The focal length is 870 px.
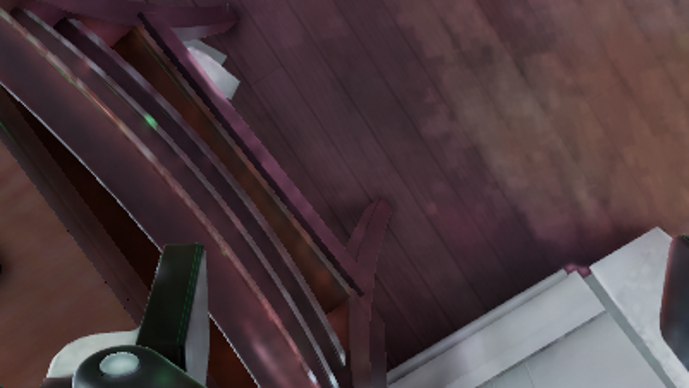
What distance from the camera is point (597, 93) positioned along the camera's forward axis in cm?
124.5

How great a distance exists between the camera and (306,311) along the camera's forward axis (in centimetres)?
68.2

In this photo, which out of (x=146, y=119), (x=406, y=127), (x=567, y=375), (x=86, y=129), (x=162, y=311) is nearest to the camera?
(x=162, y=311)

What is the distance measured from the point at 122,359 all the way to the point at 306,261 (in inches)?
29.67

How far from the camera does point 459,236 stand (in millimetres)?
1300

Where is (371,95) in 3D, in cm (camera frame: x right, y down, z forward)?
(4.0, -14.4, 127.0)

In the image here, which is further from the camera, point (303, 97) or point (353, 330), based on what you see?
point (303, 97)

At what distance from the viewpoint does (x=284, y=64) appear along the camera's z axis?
1271 millimetres

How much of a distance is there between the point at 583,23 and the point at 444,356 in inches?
20.81

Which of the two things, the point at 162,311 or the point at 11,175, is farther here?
the point at 11,175

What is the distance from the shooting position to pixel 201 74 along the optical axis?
0.91 metres

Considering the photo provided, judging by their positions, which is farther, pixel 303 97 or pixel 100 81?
pixel 303 97

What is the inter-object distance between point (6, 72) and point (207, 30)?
81.5 centimetres

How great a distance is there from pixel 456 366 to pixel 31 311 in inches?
31.26

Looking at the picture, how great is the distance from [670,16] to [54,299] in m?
0.98

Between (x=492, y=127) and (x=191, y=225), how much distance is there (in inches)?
37.96

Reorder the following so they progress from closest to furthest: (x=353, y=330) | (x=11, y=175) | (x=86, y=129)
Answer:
(x=86, y=129)
(x=11, y=175)
(x=353, y=330)

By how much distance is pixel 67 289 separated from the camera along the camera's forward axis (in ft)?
1.80

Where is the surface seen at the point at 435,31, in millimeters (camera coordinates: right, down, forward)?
(131, -233, 1246)

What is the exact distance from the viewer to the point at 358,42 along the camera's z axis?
125.7 cm

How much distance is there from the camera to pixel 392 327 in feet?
4.38

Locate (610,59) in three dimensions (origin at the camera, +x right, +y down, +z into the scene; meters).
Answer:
(0.380, -0.192, 1.234)

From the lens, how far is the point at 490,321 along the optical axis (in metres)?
1.31
